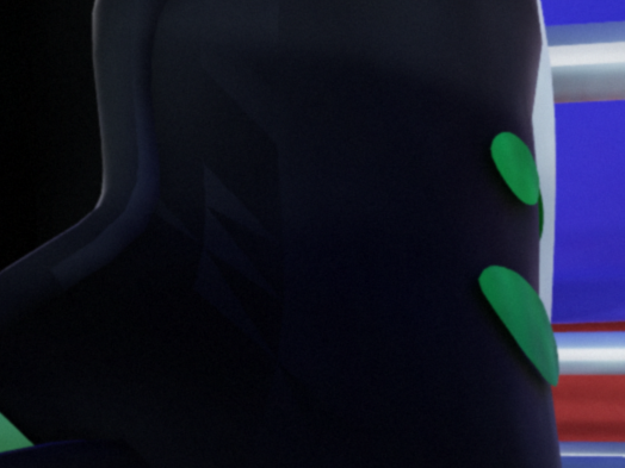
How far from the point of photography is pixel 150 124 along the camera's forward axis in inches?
2.61

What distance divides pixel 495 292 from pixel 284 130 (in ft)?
0.062

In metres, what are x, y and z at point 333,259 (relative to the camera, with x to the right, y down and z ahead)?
(0.001, 0.002, 0.065)

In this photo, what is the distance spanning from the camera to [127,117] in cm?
6.6

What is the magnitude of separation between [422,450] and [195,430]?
0.56 inches

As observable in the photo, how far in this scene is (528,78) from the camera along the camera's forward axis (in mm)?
97

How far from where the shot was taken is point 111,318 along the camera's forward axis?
59mm

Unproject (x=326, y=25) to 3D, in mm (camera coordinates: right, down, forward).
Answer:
(1, -16, 75)

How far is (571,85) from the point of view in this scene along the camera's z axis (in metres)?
0.157

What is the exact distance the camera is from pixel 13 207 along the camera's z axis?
4.18 inches

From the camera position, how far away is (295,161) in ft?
0.222

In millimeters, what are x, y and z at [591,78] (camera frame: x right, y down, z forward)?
(42, -24, 156)

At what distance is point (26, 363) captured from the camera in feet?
0.195

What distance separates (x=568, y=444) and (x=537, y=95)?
13.77 inches

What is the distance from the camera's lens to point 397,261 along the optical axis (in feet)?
0.222

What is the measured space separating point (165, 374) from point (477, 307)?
0.024 m

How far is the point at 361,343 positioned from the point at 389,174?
14 mm
